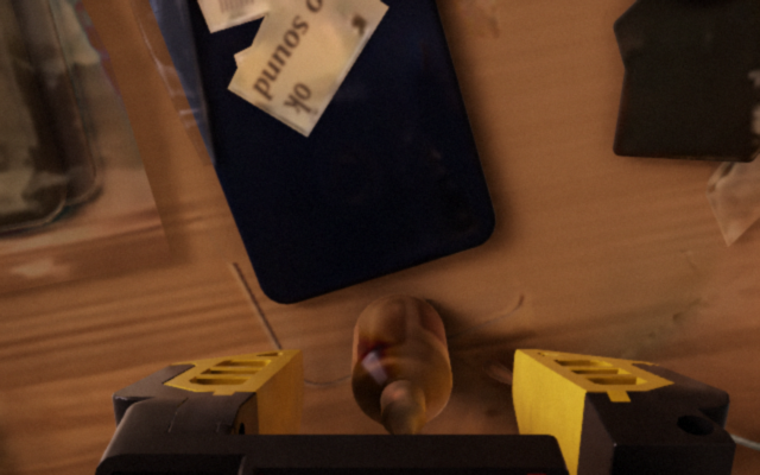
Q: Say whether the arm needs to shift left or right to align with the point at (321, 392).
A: Left
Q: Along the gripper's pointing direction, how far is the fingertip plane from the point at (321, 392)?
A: Approximately 1.1 in
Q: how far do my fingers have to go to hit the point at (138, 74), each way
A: 2.8 in to the left, 2.8 in up, 1.2 in forward
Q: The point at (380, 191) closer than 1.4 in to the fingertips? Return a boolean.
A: False
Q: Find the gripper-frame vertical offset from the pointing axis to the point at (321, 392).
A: 0.9 in down
